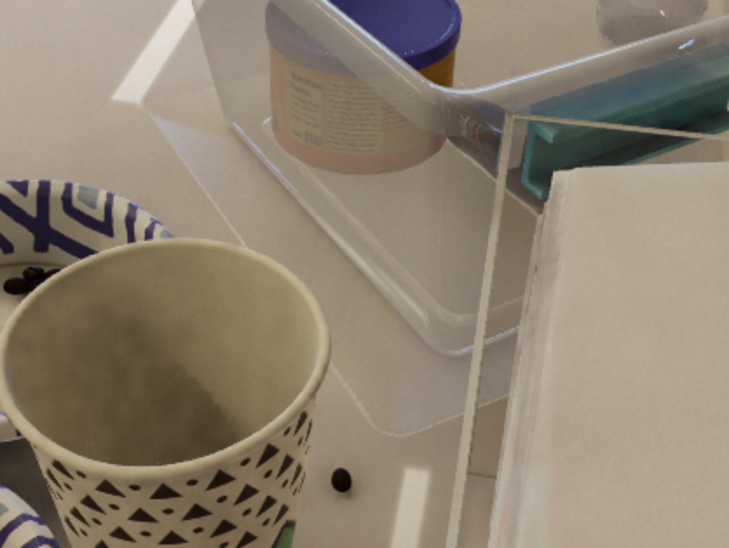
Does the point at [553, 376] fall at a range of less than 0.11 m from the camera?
No
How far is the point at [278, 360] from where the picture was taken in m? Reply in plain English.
0.337 m, roughly.
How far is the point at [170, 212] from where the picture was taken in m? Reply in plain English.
Approximately 0.526 m.
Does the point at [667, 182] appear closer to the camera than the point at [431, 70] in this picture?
Yes
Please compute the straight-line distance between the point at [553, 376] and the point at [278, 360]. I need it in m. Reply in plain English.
About 0.113 m, straight-line.
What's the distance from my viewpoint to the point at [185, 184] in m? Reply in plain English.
Around 0.543 m.
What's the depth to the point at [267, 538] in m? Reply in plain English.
It's roughly 0.312 m from the lens.
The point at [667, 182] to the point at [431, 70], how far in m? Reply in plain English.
Around 0.254 m, point to point.
